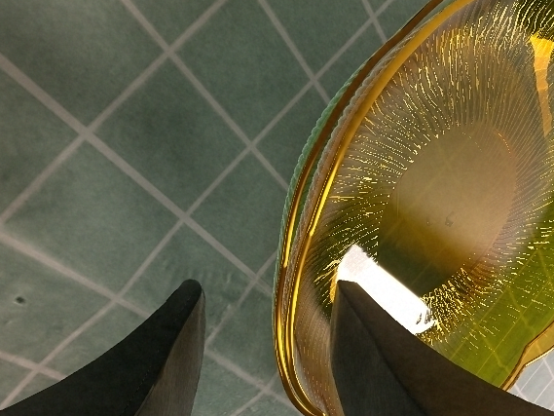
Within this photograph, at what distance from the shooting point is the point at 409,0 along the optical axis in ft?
0.593

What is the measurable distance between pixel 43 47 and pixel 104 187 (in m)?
0.046

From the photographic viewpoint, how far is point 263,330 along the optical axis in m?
0.198

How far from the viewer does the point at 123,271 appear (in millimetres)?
151

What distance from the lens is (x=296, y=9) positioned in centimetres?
15.7

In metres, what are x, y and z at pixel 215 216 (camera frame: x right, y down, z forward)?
(-0.025, 0.004, 0.168)

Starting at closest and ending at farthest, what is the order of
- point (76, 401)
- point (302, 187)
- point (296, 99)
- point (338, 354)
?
1. point (76, 401)
2. point (338, 354)
3. point (302, 187)
4. point (296, 99)

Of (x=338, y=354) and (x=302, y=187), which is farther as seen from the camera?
(x=302, y=187)

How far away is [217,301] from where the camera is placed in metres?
0.178

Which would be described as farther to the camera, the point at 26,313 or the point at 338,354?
the point at 26,313

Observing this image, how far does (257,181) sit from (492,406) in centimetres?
12.7

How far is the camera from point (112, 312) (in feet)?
0.507

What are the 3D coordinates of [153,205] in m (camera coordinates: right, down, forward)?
(-0.047, -0.001, 0.153)

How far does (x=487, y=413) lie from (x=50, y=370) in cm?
15.7

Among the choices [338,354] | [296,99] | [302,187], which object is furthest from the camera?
[296,99]

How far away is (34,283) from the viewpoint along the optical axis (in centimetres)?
13.6

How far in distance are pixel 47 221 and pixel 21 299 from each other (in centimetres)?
2.9

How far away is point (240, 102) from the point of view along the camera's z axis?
6.24 inches

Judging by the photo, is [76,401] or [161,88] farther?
[161,88]

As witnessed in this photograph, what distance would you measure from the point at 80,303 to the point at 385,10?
0.566ft

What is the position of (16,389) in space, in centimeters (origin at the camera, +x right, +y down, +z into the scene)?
(-9.7, 6.8, 15.3)

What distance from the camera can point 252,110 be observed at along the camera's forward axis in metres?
0.162

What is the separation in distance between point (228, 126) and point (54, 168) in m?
0.063
